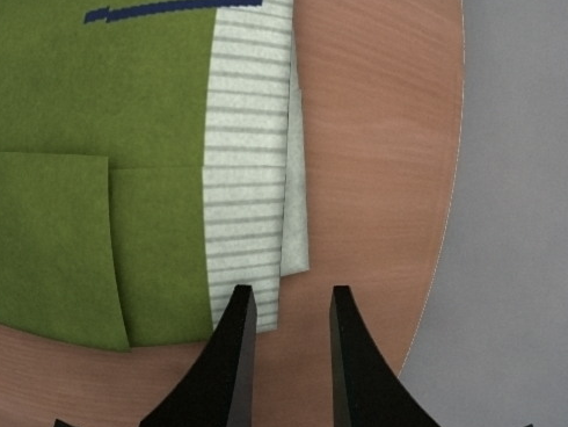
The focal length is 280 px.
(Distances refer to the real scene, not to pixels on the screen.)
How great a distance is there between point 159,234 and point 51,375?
11.9 cm

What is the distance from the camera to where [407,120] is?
13.8 cm

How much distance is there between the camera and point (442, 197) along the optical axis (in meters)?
0.161

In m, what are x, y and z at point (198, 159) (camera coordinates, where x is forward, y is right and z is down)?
(0.096, -0.031, -0.019)

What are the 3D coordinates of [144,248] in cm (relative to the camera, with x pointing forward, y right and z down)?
(9.7, -5.3, 1.4)

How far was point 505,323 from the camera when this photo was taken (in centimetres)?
12.2

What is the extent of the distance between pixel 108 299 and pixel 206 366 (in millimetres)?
47

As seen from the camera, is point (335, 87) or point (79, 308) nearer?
point (79, 308)

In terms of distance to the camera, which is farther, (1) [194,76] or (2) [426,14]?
(2) [426,14]

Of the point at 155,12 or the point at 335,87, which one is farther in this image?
the point at 335,87

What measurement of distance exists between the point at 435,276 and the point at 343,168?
0.116 metres

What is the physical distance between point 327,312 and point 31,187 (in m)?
0.151

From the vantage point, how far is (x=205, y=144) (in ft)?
0.315

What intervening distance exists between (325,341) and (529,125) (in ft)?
0.570

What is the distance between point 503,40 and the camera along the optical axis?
116 mm

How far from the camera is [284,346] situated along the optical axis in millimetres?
145

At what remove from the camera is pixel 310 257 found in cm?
13.6

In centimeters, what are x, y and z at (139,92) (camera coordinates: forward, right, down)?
(8.4, -5.2, -4.1)

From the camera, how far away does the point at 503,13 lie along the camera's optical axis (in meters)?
0.110

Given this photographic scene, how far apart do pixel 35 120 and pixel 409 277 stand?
8.30 inches

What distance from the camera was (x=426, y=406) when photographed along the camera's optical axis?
16.7cm
